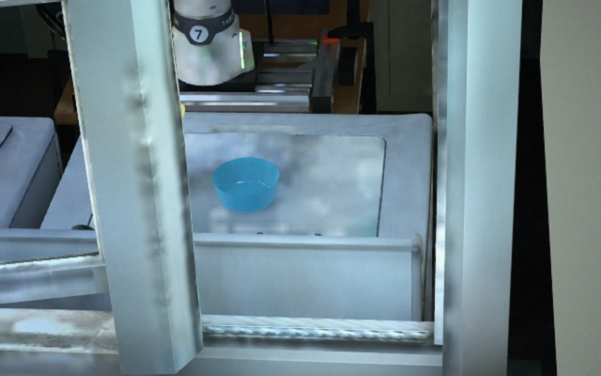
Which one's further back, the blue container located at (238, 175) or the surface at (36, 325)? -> blue container located at (238, 175)
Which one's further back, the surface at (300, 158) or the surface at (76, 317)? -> surface at (300, 158)
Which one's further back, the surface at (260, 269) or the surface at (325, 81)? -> surface at (325, 81)
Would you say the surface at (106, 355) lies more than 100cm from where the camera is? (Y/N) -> Y
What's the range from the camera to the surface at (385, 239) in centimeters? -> 217
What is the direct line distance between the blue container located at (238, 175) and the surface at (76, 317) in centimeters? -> 63
